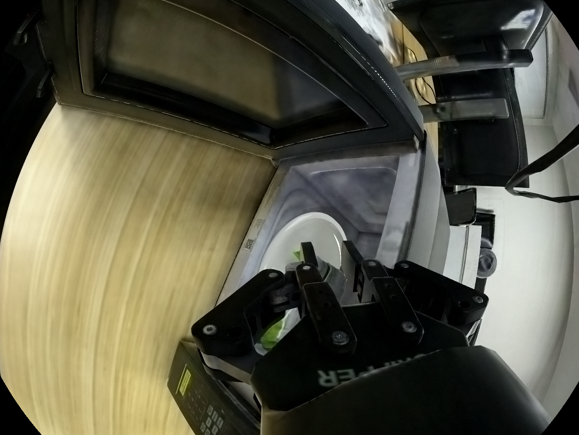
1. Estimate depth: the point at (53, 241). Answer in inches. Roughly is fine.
I'd estimate 7in.
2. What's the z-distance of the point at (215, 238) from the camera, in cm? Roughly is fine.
Estimated at 33cm.
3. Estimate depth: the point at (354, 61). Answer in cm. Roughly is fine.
About 12cm.
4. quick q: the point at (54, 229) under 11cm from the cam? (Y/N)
N
